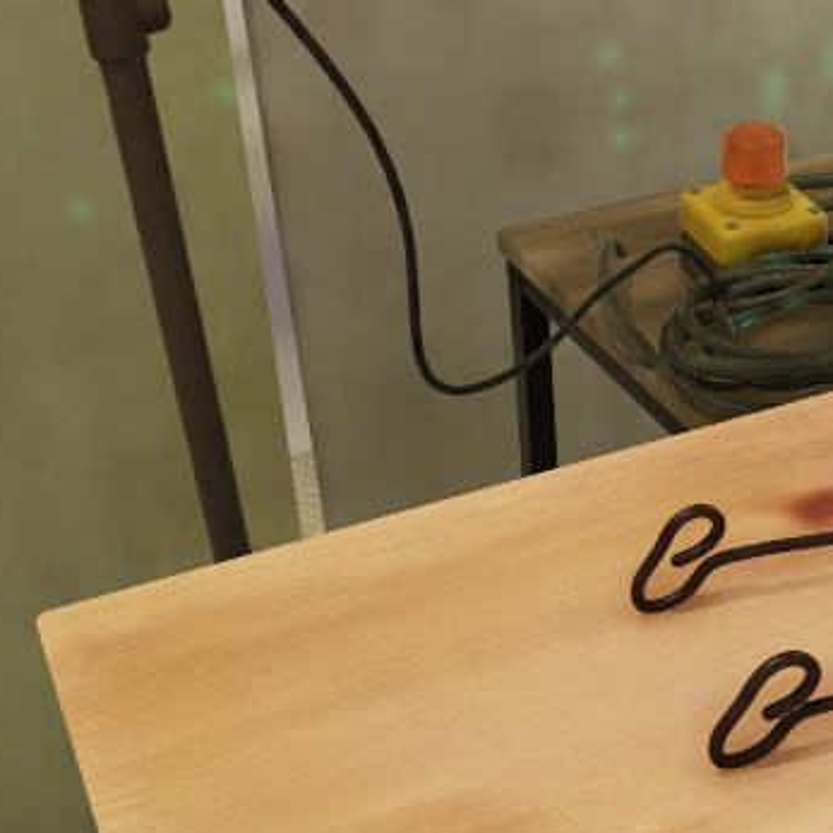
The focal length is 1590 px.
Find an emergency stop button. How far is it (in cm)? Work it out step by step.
Pixel: (750, 202)
Endpoints: (730, 127), (760, 256)
Span in pixels = sqrt((760 - 730)^2 + (256 - 127)^2) = 132 px
True span: about 8.2 cm
Depth = focal length * true span / span in pixels = 1590 * 8.2 / 132 = 98.8 cm
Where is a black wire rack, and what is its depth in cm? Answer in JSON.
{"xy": [800, 702], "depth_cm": 42.2}
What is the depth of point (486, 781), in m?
0.428
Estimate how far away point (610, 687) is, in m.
0.460
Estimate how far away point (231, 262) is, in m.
1.163
